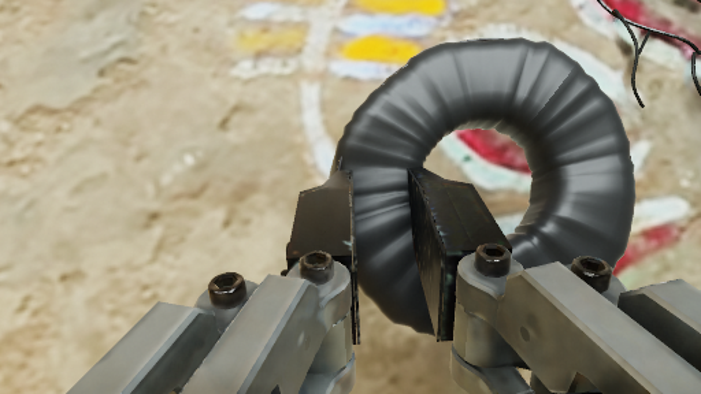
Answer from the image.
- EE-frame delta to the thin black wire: 11.0 cm right / 2.3 cm up / 6.2 cm forward
